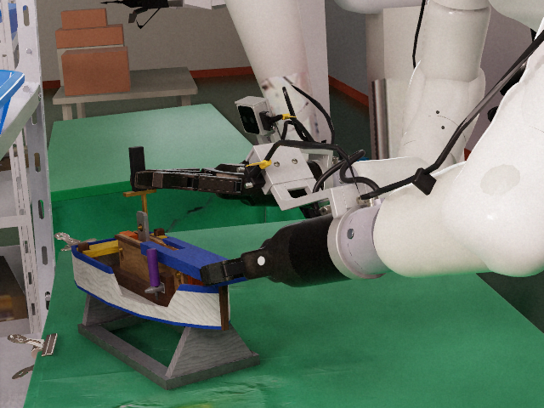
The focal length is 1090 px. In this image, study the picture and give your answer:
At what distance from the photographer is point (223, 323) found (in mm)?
1170

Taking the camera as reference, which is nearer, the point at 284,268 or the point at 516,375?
the point at 284,268

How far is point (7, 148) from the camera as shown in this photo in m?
1.23

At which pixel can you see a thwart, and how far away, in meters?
(94,250), 1.347 meters

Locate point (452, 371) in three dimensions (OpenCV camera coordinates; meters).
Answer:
(0.198, 0.184, 1.196)

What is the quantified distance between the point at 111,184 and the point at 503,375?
4.718 feet

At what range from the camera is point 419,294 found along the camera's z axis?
4.846 ft

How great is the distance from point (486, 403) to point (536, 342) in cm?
18.9

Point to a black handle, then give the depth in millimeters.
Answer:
[134,161], 1293 millimeters

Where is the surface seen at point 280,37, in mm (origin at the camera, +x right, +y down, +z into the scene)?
(22, -411, 2702)

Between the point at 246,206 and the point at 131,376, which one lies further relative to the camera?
the point at 246,206

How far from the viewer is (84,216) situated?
8.027 ft

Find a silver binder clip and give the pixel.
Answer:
[38,343]

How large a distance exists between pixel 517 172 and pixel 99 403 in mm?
598

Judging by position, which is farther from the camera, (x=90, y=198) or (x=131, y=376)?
(x=90, y=198)

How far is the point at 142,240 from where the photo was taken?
4.327 feet

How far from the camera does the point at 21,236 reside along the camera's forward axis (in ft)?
8.32

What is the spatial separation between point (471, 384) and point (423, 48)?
61.3cm

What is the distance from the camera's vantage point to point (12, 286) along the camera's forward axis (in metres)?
2.84

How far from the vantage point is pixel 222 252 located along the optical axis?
5.766 feet
